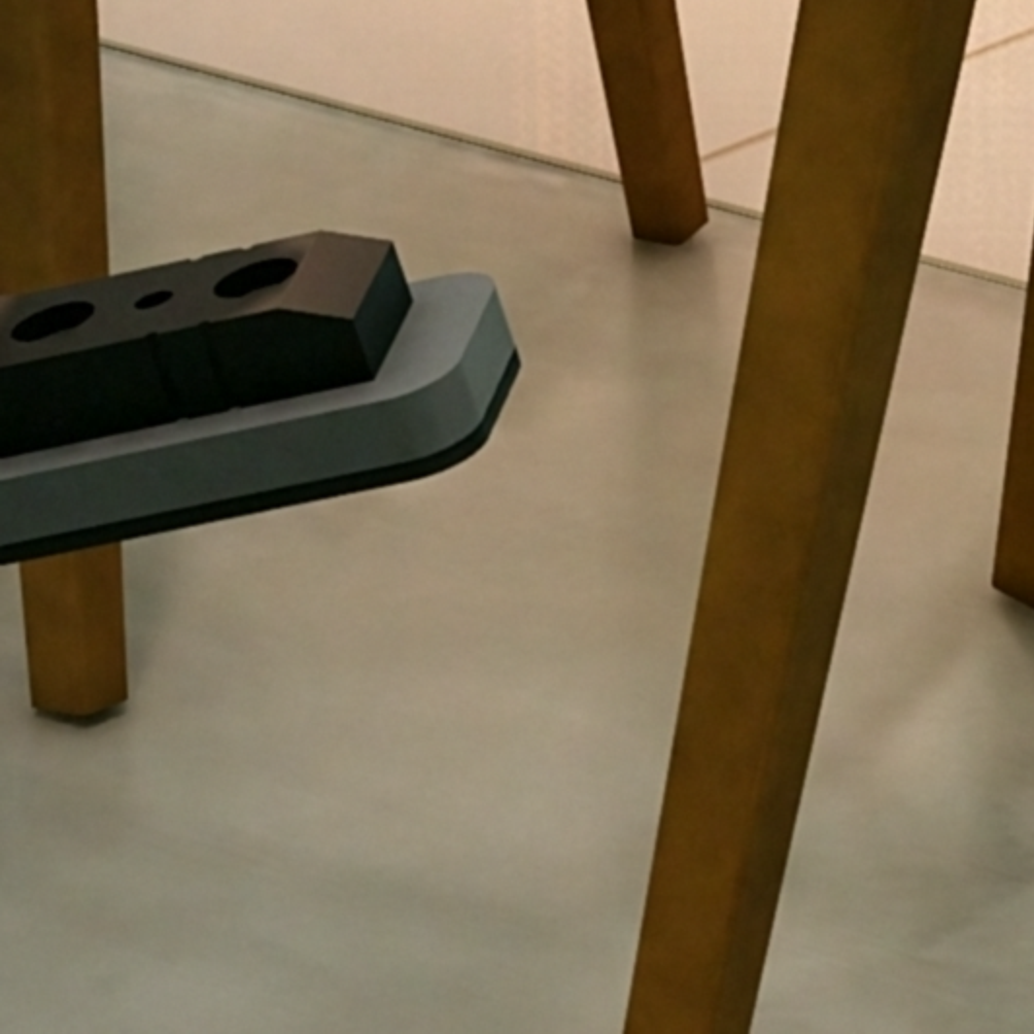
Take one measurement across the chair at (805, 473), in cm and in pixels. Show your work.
True size: about 3.0 cm
Opposite edges: (721, 455), (870, 487)
Size in pixels = sqrt((870 - 721)^2 + (487 - 455)^2) = 152 px
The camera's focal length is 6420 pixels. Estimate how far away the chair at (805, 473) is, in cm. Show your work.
Depth = focal length * true size / size in pixels = 6420 * 3.0 / 152 = 126.7 cm
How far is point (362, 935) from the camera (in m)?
1.42
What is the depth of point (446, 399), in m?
0.46
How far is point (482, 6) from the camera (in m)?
2.12
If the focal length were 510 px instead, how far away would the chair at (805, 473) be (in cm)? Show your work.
Depth = focal length * true size / size in pixels = 510 * 3.0 / 152 = 10.1 cm
